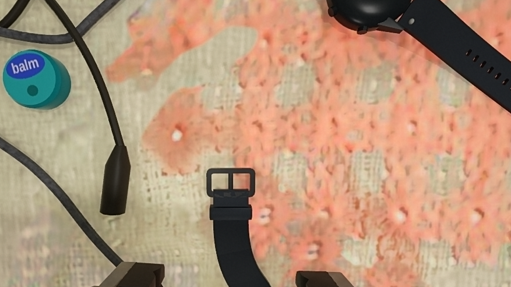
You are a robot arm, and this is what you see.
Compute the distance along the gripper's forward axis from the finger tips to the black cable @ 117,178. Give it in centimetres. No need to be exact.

4 centimetres

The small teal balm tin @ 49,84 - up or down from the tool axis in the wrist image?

up

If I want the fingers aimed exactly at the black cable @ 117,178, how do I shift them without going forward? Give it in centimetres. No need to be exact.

left by 6 centimetres, up by 3 centimetres

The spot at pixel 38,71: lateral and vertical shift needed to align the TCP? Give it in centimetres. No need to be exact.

left by 10 centimetres, up by 9 centimetres

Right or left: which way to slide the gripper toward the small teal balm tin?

left

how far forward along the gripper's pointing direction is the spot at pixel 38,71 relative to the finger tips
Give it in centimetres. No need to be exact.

4 centimetres

